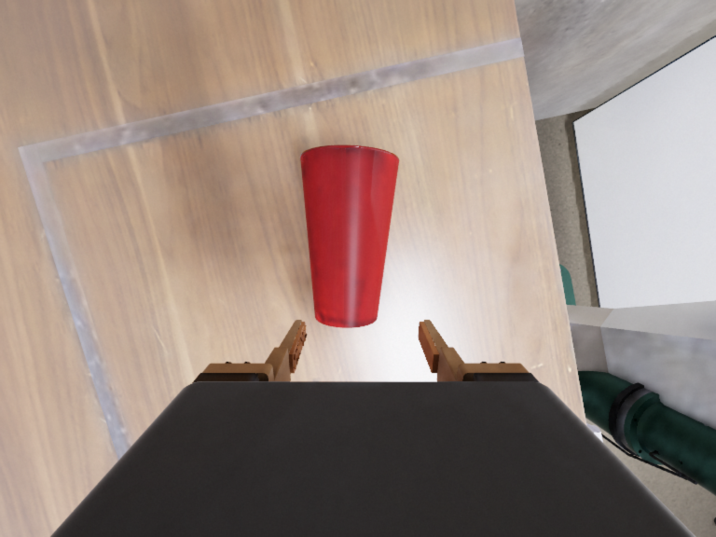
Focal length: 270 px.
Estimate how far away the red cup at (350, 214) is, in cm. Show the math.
Physical size ~ 13.5 cm
Opposite edges: (350, 144), (350, 327)
Size in pixels = 327 - 144 = 183 px
Depth = focal length * physical size / size in pixels = 270 * 13.5 / 183 = 19.9 cm
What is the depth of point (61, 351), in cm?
26.0
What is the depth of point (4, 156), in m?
0.248
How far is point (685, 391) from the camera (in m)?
0.435
